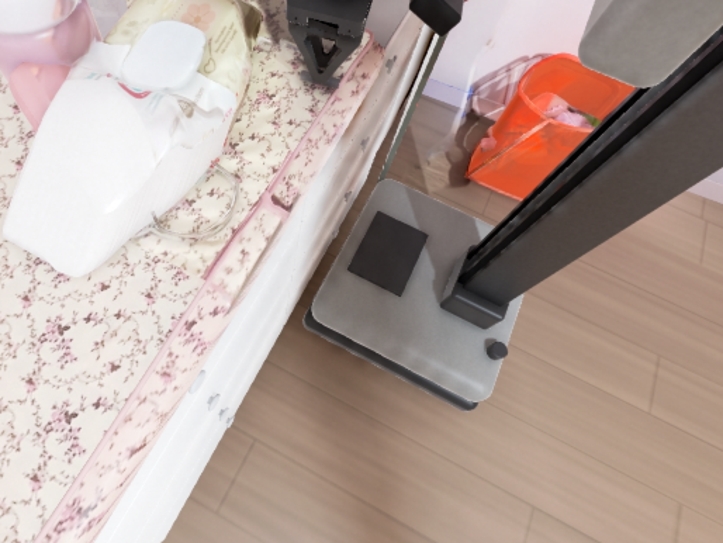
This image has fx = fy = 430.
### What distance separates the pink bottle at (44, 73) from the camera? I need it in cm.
Depth: 32.7cm.

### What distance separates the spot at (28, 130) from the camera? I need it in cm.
Depth: 37.4cm.

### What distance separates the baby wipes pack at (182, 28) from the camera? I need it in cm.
Depth: 38.9cm.

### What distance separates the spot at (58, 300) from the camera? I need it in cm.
Depth: 31.9cm.

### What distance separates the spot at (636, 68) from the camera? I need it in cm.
Depth: 49.3cm.

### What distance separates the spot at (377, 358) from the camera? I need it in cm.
Depth: 111.2cm.

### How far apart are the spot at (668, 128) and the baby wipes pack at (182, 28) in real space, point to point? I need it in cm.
approx 55.6cm

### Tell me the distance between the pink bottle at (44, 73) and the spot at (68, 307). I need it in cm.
roughly 20.0cm

